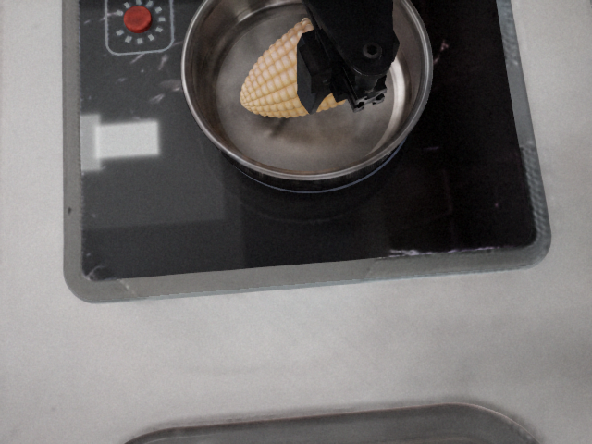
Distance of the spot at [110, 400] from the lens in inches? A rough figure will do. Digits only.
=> 13
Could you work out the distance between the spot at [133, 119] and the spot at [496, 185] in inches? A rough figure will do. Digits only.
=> 6
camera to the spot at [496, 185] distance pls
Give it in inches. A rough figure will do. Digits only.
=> 13
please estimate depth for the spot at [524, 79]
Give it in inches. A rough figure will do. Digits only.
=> 14
